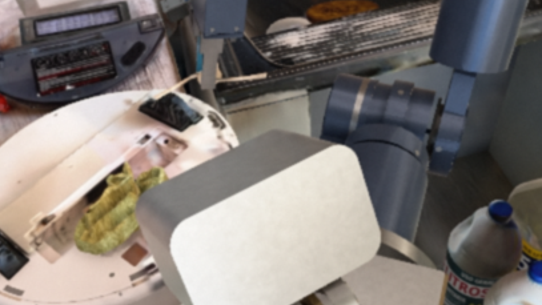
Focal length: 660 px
Relative to the camera, the point at (183, 213) sits at a depth of 32 cm.
Between the point at (437, 112) and the robot vacuum water tank at (133, 39), the distance is 48 cm.
From where the picture was taken, the robot vacuum water tank at (133, 39) is about 101 cm away.
The range from the camera to the point at (316, 241) is 34 cm.
Seen from the camera, the point at (133, 109) lies at a depth of 85 cm.
From the lens, the point at (417, 171) is about 71 cm away.
